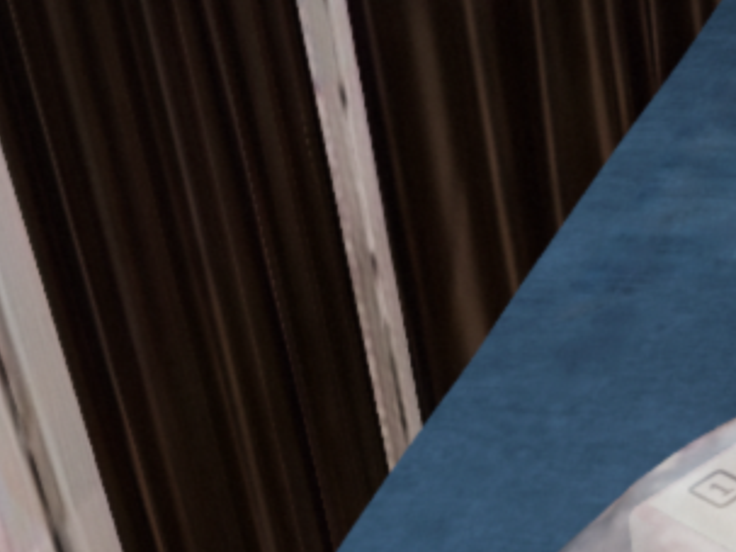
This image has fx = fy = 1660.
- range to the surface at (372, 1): 103 cm
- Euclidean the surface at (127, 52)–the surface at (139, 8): 3 cm
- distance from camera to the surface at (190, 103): 76 cm
